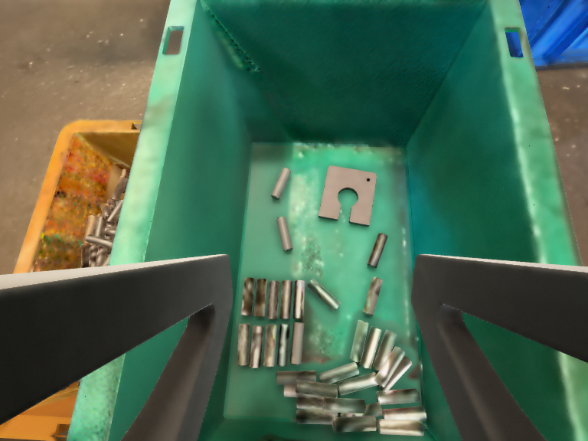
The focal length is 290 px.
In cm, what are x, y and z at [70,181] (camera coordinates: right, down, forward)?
(-24.6, -4.3, 33.0)

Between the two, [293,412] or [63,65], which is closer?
[293,412]

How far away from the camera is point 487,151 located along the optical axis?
16.2cm

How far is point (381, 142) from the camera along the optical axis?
29.9 centimetres

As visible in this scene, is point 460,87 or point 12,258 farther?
point 12,258

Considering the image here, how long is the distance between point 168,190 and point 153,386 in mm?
95

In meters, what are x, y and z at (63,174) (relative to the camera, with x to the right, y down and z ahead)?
(-0.246, -0.050, 0.322)

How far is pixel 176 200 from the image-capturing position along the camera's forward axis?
0.520 ft

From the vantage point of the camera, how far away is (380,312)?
256 mm

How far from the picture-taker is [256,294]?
26.1 centimetres

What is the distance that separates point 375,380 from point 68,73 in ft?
2.493

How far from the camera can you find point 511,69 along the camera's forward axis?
0.149 metres

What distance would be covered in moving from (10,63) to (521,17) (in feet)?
2.828

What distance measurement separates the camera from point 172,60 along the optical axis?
16.5 cm

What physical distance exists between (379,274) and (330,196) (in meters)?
0.088

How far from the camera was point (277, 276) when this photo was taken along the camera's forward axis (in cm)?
27.2
